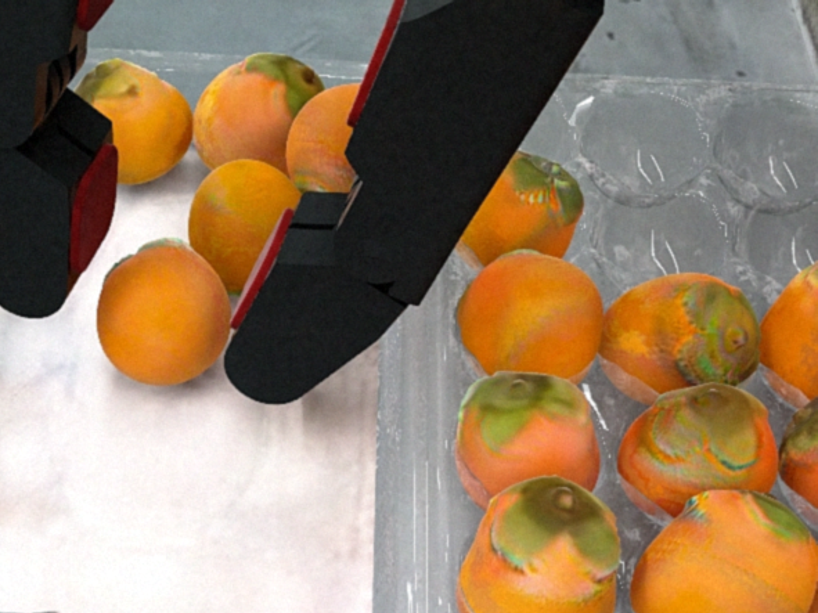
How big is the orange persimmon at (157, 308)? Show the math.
True size ≈ 4.3 cm
Opposite edges: (123, 257), (200, 373)
Size in the image = sqrt((200 - 123)^2 + (373 - 257)^2) = 139 px
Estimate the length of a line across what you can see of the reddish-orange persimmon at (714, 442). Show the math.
True size ≈ 4.2 cm
Opposite edges: (617, 470), (769, 427)
Size in the image = sqrt((769 - 617)^2 + (470 - 427)^2) = 158 px
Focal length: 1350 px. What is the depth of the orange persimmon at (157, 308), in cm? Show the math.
Distance = focal length * true size / size in the image = 1350 * 4.3 / 139 = 41.8 cm
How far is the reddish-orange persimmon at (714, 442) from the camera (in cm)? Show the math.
Distance = focal length * true size / size in the image = 1350 * 4.2 / 158 = 35.9 cm
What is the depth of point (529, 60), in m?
0.302
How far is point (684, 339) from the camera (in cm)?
38.6
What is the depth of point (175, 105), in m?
0.455
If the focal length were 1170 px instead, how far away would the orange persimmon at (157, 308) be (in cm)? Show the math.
Distance = focal length * true size / size in the image = 1170 * 4.3 / 139 = 36.2 cm
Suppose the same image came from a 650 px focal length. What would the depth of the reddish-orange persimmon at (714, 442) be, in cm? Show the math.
Distance = focal length * true size / size in the image = 650 * 4.2 / 158 = 17.3 cm
